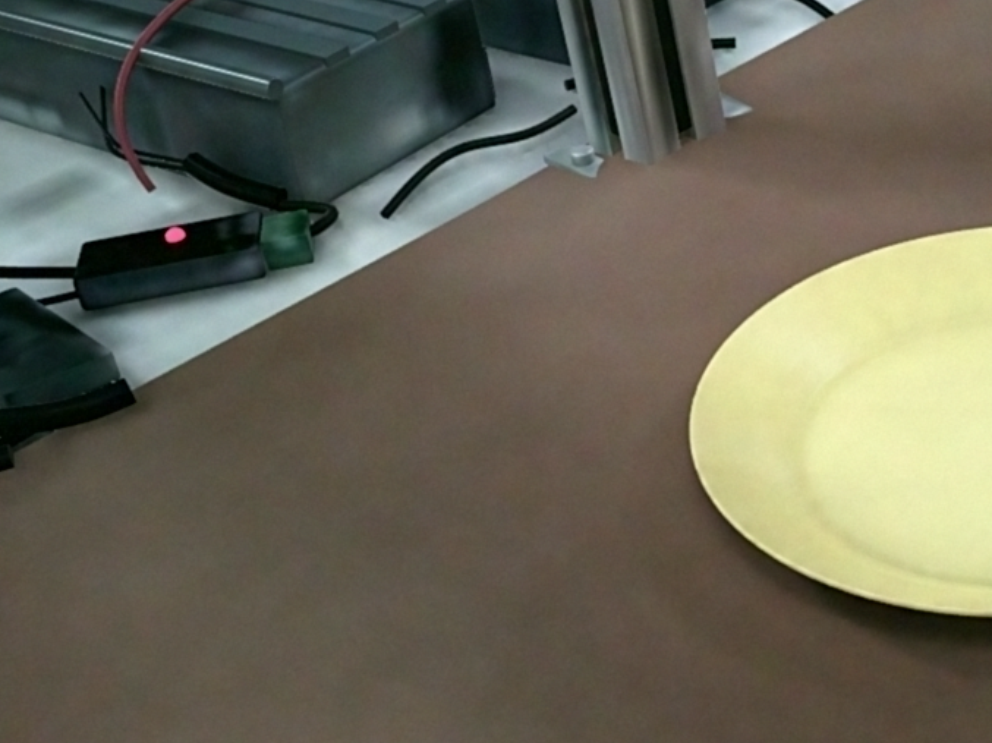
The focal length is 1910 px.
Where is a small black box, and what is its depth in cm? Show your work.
Position in the image: (255, 244)
Opposite edges: (73, 278), (310, 234)
Apparent span = √((310 - 73)² + (278 - 234)²) = 241 px
True span ≈ 8.4 cm
Distance = focal length · true span / apparent span = 1910 · 8.4 / 241 = 66.6 cm
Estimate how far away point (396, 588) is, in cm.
52.4
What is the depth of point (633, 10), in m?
0.665
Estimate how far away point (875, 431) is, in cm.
55.0
